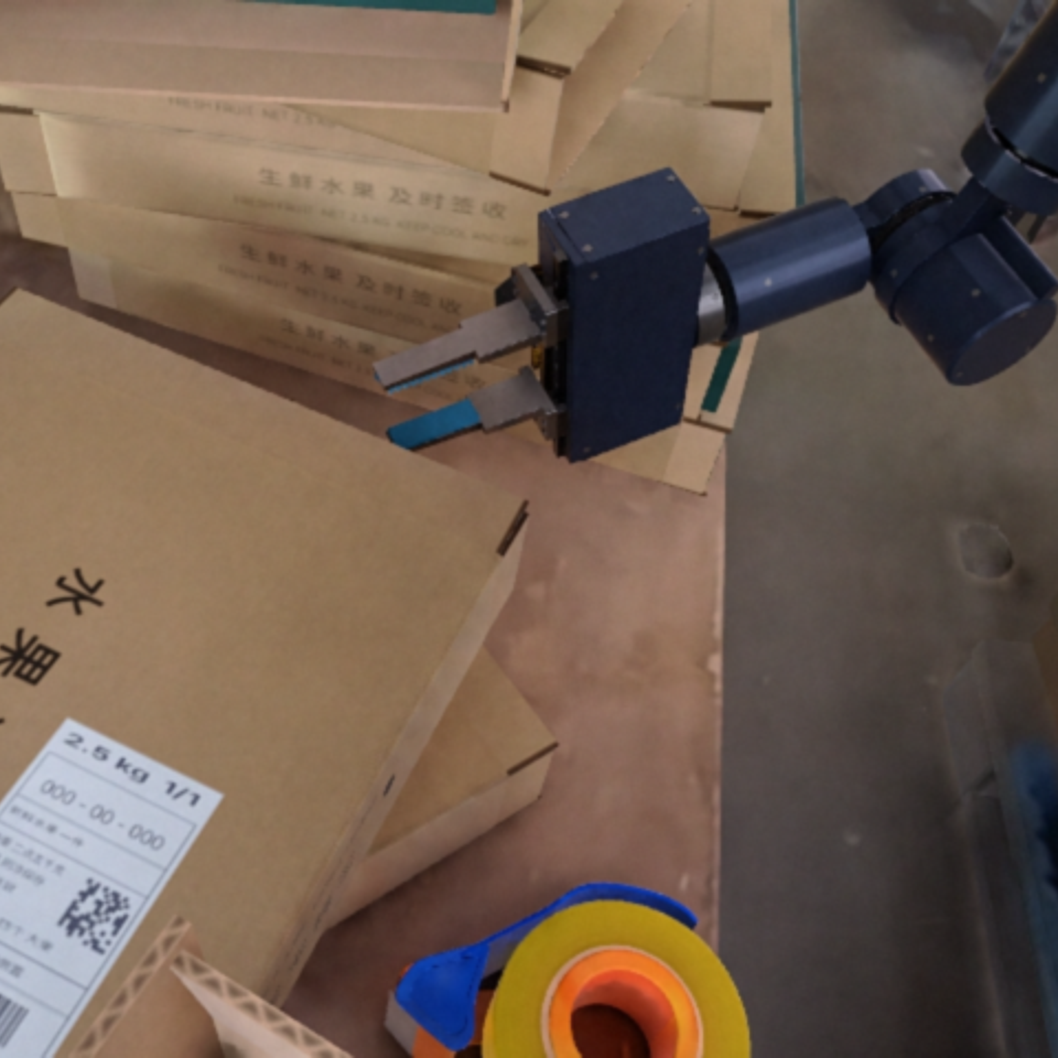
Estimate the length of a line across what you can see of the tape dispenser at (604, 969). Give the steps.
Physical size ≈ 17.3 cm
Edge pixels: (403, 969), (727, 969)
Apparent size = 727 − 403 = 324 px
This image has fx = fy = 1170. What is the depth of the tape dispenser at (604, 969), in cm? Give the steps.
Depth = focal length × physical size / apparent size = 1170 × 17.3 / 324 = 62.5 cm
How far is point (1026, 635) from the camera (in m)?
1.768
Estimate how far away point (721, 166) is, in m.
0.725
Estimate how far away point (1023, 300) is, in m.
0.595
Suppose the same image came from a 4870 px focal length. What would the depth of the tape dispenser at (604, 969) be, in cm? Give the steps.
Depth = focal length × physical size / apparent size = 4870 × 17.3 / 324 = 260.0 cm
